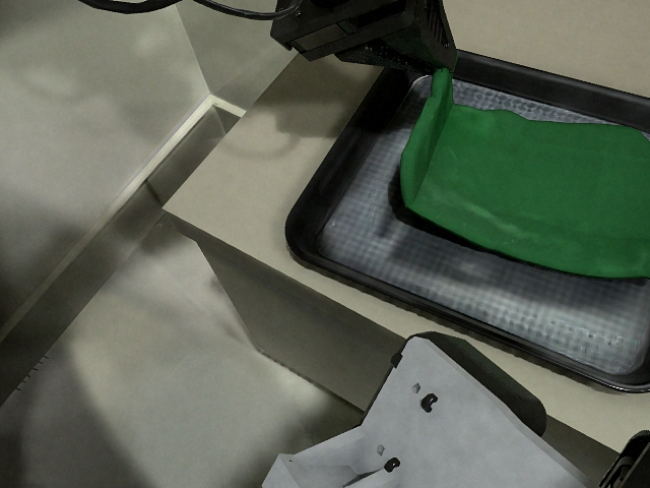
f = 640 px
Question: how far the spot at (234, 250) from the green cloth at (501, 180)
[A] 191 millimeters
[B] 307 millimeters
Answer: A

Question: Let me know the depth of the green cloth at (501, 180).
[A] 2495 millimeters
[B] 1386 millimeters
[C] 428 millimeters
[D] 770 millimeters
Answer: C

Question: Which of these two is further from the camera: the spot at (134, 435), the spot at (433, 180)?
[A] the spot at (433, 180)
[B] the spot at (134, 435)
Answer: B

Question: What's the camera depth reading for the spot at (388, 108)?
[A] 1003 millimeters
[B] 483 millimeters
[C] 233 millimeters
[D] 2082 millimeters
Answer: B

